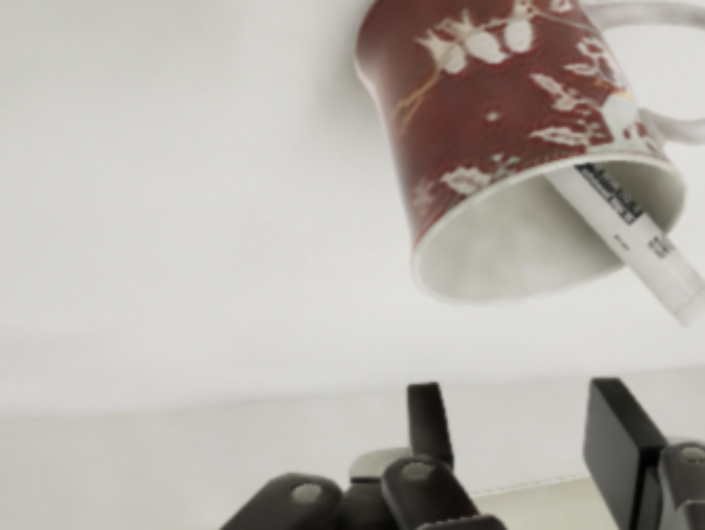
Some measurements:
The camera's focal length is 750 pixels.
How far back from the lens is the surface at 153,55? Answer in centimeters.

25.1 centimetres

Is the surface at 429,275 located more distant from the camera compared to the surface at 404,484?

yes

how about the surface at 444,39, is it farther than 50 centimetres from the camera

no

Need depth of the surface at 368,404 from the camera. Answer in centimeters.

65.0 centimetres

Is the camera more than 50 centimetres away from the surface at 503,226?

no

What's the camera's distance to the surface at 482,205? Answer in centimeters.

28.3 centimetres

